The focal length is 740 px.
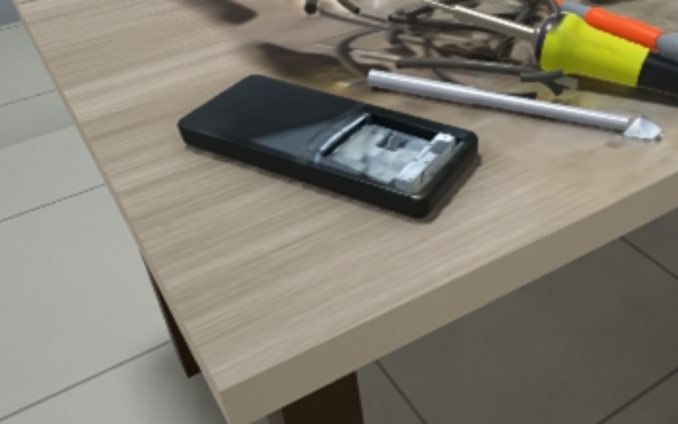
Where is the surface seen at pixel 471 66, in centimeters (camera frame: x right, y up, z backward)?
(6.8, 7.5, -36.7)

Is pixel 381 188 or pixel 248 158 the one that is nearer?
pixel 381 188

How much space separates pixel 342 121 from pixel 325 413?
5.67 inches

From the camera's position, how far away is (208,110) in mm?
374

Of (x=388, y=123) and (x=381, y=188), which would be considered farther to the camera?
(x=388, y=123)

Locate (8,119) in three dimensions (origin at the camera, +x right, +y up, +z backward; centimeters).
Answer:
(-62.3, 18.2, -148.9)

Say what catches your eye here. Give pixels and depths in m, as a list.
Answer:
- black rectangular box (367, 165): 0.328 m
- yellow black soldering iron (586, 43): 0.361 m

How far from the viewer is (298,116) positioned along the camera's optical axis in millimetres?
361

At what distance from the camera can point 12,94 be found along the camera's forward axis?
1569mm

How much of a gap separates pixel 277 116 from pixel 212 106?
36 mm

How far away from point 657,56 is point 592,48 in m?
0.033

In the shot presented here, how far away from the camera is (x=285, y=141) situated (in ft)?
1.130

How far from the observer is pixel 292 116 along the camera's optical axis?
1.186ft

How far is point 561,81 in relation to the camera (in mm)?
359

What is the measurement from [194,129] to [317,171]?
2.86 inches

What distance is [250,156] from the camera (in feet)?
1.137

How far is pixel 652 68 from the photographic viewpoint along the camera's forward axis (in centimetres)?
34.8
